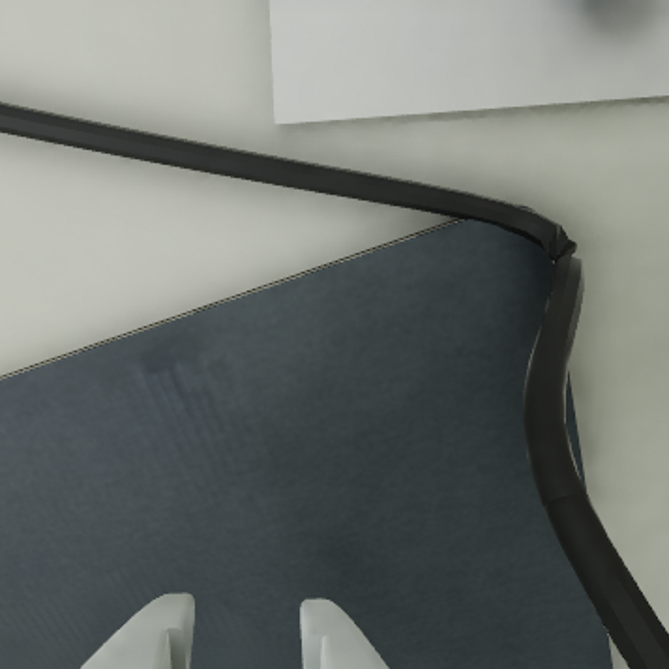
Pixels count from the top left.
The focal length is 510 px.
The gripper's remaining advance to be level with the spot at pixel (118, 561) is 3.0 centimeters.
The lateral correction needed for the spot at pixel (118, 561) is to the left.
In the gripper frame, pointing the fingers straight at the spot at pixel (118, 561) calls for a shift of 2.3 centimeters left and 2.0 centimeters down.
